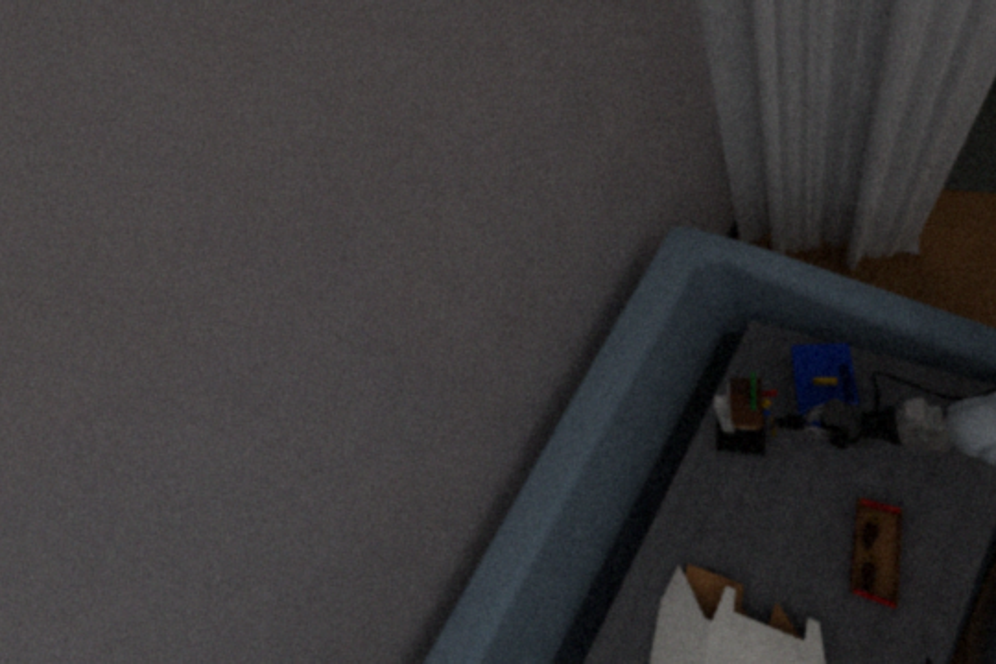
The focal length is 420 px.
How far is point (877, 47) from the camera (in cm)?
97.5
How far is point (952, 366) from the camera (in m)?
0.902
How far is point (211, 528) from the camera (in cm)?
59.4
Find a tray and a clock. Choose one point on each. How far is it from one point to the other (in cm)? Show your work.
Tray: at (886, 596), depth ≈ 77.3 cm
Clock: at (753, 419), depth ≈ 78.1 cm
Offset across the image ≈ 40.6 cm
Depth offset = 78.1 - 77.3 = 0.8 cm
Distance = sqrt(offset across the image^2 + depth offset^2) = sqrt(40.6^2 + 0.8^2) = 40.6 cm
